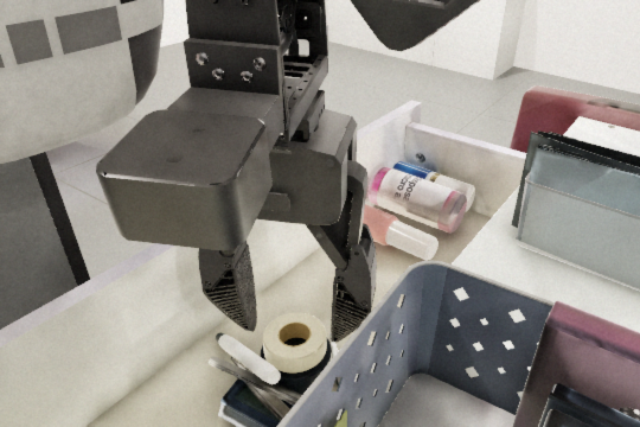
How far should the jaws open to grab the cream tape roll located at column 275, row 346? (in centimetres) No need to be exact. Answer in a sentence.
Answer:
The breadth of the cream tape roll located at column 275, row 346 is about 5cm.
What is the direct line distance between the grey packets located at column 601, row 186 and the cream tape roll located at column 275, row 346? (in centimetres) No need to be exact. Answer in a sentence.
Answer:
From the grey packets located at column 601, row 186 to the cream tape roll located at column 275, row 346 it is 25cm.
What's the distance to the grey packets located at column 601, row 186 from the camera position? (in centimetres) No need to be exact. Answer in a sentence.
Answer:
The photo places the grey packets located at column 601, row 186 at a depth of 30cm.
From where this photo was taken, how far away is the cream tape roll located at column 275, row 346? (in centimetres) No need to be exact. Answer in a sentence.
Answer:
The depth at the cream tape roll located at column 275, row 346 is 37cm.
